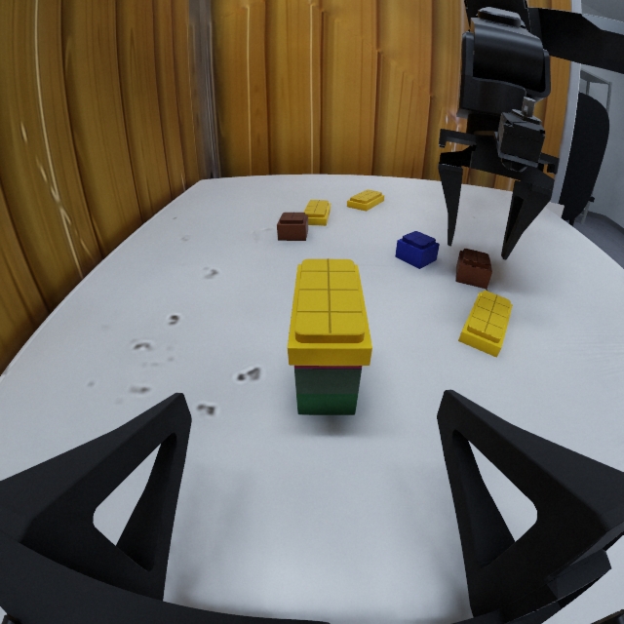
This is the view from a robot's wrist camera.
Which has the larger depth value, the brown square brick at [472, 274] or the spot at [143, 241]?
For the brown square brick at [472, 274] versus the spot at [143, 241], the deeper object is the spot at [143, 241].
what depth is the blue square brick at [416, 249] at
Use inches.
The range from the camera to the blue square brick at [416, 249] is 11.4 in.
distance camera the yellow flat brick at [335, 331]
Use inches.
Looking through the camera, the yellow flat brick at [335, 331] is about 4.6 in away.
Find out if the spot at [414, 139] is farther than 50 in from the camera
No
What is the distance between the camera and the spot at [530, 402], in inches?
The range from the camera to the spot at [530, 402] is 6.6 in.
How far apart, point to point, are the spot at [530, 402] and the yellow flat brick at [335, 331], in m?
Measured in 3D, the distance from the spot at [530, 402] to the yellow flat brick at [335, 331] is 0.149 m.
